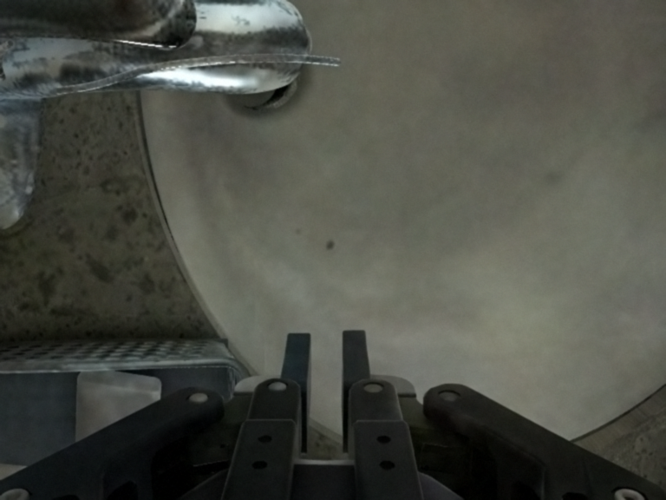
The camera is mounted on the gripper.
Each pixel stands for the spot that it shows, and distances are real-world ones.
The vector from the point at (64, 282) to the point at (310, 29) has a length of 23.3 cm.
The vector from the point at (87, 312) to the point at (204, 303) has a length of 5.6 cm.
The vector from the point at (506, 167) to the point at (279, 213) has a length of 15.8 cm.
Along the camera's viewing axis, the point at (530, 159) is 45.1 cm out.
